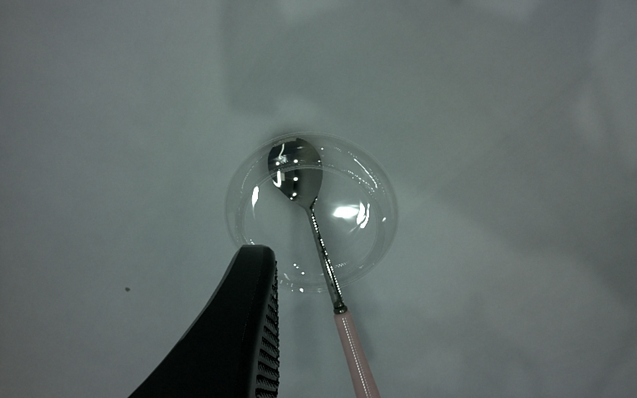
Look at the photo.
If the end effector travels 38 cm straight along where it's pointed, does it stop short of the spoon? Write 1 for yes and 0 for no.
0

does the gripper need to shift left to line up with the spoon
Write 1 for yes and 0 for no.
1

Please say whether the surface at column 378, row 145 lies to the right of the robot's hand. Write 1 for yes and 0 for no.
0

